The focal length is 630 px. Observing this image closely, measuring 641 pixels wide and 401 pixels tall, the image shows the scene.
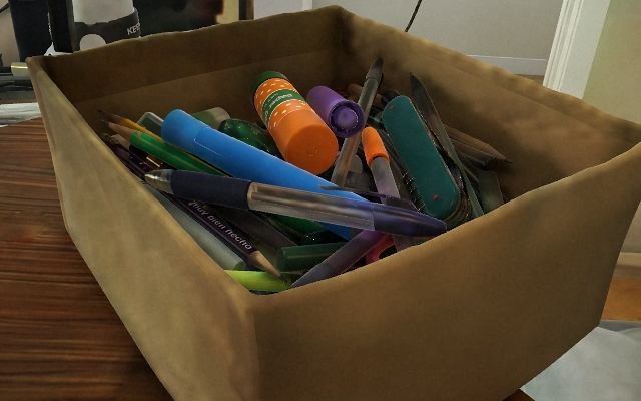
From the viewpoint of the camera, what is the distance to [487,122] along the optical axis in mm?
343

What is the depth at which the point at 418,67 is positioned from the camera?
37.3cm

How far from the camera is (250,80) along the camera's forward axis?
15.97 inches

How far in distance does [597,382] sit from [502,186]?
16.67 inches

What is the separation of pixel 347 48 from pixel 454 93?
0.313 feet

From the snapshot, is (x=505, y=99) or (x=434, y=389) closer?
(x=434, y=389)

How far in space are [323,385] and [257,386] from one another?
0.02 meters

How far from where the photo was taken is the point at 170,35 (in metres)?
0.36

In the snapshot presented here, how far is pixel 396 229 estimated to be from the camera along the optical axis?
240 millimetres

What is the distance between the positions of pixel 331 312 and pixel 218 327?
0.04 metres

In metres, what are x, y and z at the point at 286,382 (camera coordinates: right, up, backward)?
(-0.010, -0.053, -0.183)

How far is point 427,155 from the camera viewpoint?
0.993 feet

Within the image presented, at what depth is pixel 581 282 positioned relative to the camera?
0.27 meters

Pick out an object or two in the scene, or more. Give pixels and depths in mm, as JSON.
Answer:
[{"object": "patterned pencil", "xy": [238, 244], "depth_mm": 268}, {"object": "teal pocket knife", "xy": [442, 178], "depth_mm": 289}, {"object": "green pencil", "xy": [182, 162], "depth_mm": 307}]

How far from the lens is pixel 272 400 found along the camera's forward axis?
18.4 cm

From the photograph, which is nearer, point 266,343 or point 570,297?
point 266,343

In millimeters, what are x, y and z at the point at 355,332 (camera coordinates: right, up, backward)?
(10, -39, -187)

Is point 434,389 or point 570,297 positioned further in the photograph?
point 570,297
